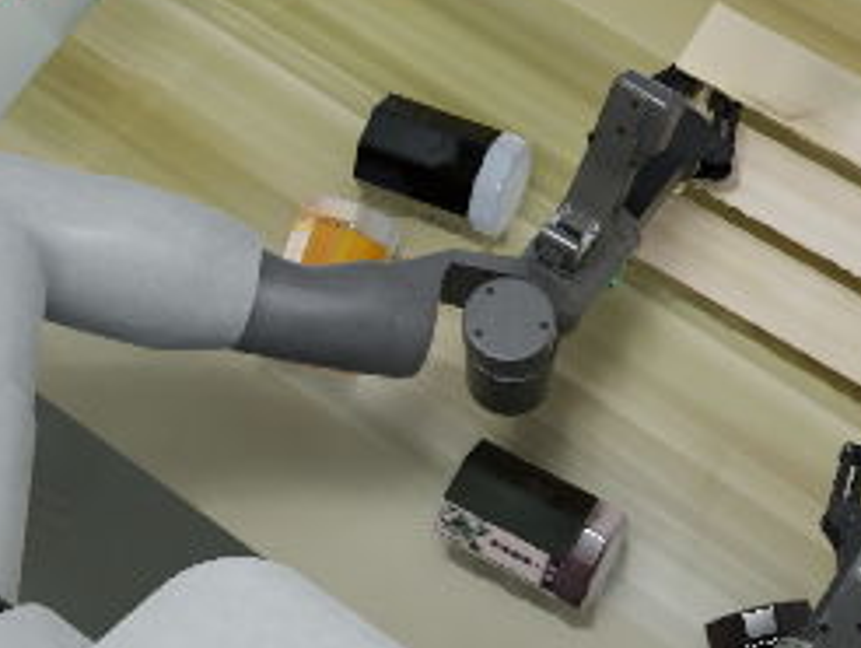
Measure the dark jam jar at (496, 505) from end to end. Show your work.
Actual size: about 9.2 cm
Endpoints: (451, 481), (573, 546)
Size in the image = sqrt((573 - 451)^2 + (546 - 481)^2) = 138 px
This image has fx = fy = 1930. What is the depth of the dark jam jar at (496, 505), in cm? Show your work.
Depth = focal length * actual size / size in the image = 1930 * 9.2 / 138 = 128.7 cm
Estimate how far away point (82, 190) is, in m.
1.092
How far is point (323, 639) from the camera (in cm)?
62.4
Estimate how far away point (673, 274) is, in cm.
134.4
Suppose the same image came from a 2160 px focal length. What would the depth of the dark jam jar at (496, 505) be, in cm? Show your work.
Depth = focal length * actual size / size in the image = 2160 * 9.2 / 138 = 144.0 cm
